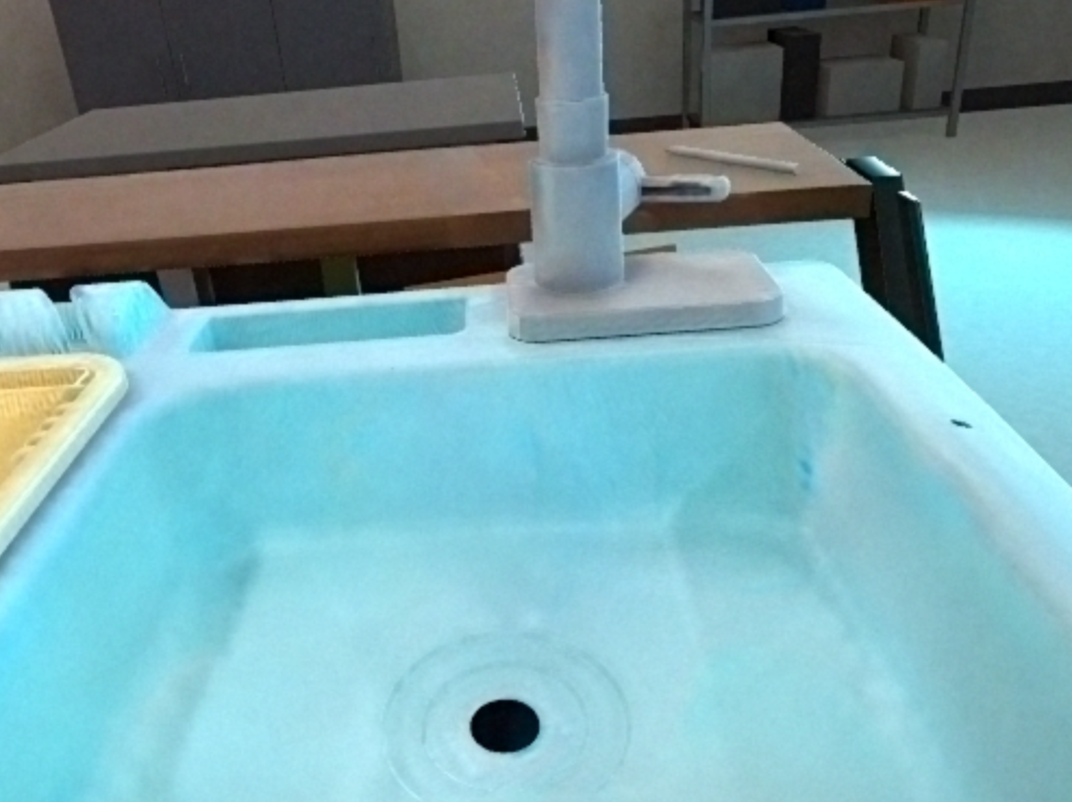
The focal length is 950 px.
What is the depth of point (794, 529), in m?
0.289
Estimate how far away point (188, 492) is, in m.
0.291
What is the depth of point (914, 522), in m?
0.219
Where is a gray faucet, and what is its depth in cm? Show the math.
Pixel: (664, 303)
Edge pixels: (507, 305), (780, 284)
Size in pixels = √((780 − 507)² + (305 − 284)²) = 274 px
Real size ≈ 8.5 cm
Depth = focal length × real size ÷ size in pixels = 950 × 8.5 ÷ 274 = 29.5 cm
